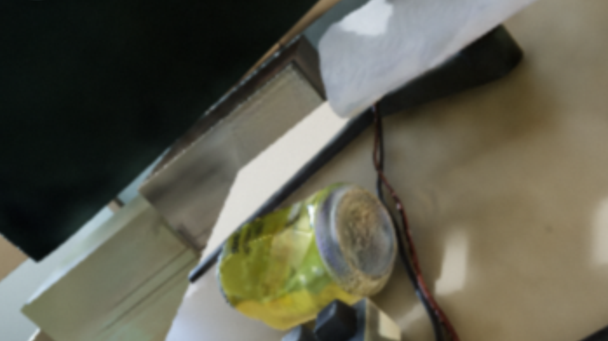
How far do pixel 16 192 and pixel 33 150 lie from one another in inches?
1.73

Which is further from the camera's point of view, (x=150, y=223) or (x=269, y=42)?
(x=150, y=223)

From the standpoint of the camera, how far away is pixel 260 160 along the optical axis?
0.871 m

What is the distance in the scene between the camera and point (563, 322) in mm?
214

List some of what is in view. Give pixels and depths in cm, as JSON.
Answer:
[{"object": "yellow can", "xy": [349, 232], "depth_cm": 32.7}]

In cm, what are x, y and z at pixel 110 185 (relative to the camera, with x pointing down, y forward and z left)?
(1.4, 55.8, 18.6)

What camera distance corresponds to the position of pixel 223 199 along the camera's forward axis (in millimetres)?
1633

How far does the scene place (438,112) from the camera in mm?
492

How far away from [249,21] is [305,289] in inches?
13.96

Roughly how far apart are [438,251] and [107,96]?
1.189 feet

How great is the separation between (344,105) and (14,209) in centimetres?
37.5

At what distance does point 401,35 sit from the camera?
314mm

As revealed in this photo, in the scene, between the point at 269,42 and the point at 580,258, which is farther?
the point at 269,42

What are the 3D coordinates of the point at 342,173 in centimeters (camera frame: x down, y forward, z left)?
(0.3, 54.7, -3.8)

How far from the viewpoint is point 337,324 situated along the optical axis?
0.255 m

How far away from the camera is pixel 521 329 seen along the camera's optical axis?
0.227m

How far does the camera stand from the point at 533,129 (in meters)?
0.348
